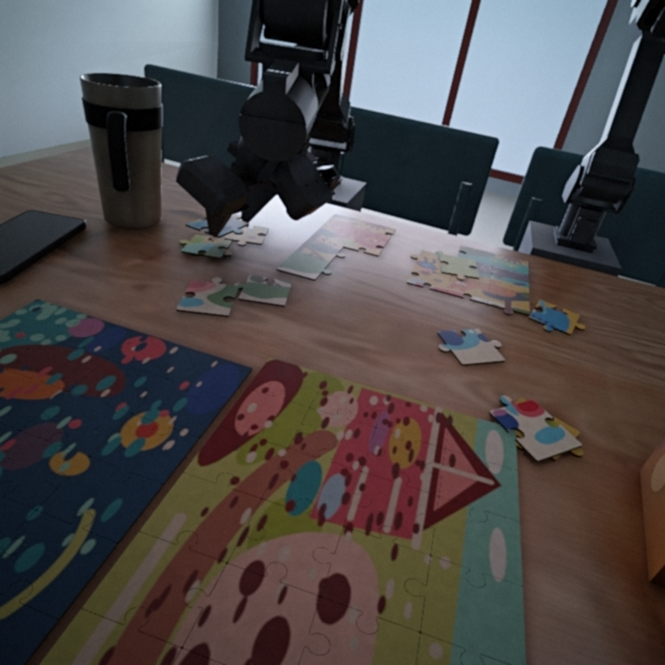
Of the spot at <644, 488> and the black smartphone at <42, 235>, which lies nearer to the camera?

spot at <644, 488>

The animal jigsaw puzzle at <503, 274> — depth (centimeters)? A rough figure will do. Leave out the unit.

69

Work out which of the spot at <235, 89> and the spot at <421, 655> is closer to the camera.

spot at <421, 655>

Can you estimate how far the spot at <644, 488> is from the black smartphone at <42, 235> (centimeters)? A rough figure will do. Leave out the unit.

66

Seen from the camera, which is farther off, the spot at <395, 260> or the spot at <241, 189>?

spot at <395, 260>

